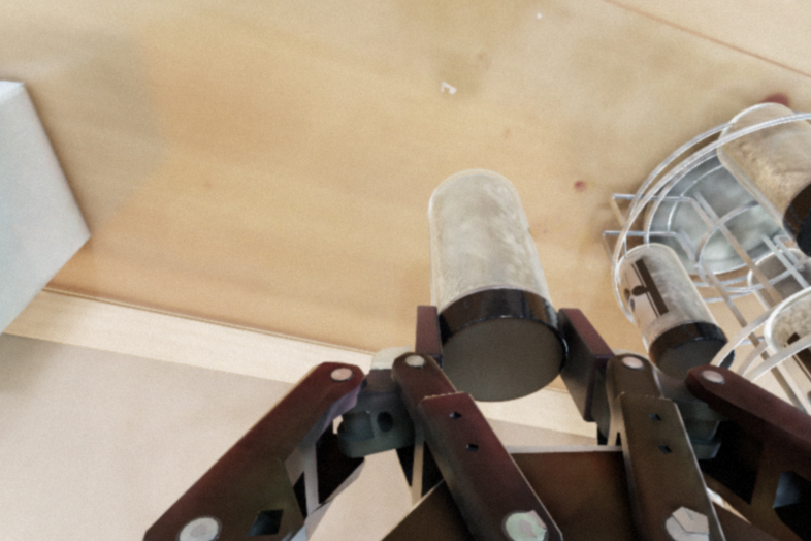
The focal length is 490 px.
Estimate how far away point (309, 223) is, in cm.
34.6
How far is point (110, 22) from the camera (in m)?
0.264
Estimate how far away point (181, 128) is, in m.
0.302
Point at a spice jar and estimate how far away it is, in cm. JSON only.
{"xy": [478, 259], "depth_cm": 16.7}
